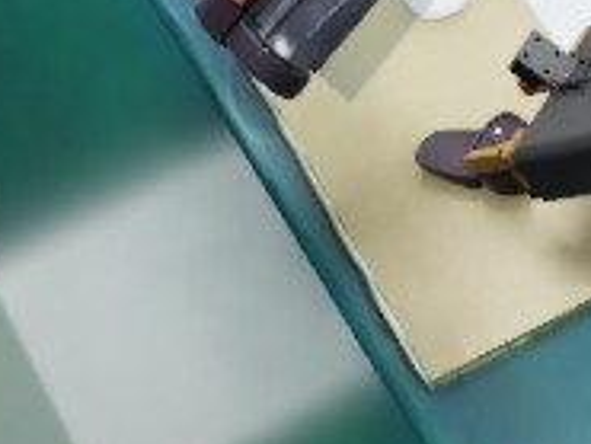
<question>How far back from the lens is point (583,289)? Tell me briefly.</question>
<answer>Along the camera's viewing axis, point (583,289) is 3.34 meters out.</answer>
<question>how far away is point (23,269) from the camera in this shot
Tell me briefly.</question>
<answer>The depth of point (23,269) is 3.58 meters.</answer>
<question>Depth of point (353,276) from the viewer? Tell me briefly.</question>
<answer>From the lens, point (353,276) is about 3.44 meters away.</answer>
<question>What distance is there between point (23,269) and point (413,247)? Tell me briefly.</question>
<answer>The distance from point (23,269) to point (413,247) is 0.30 meters.</answer>
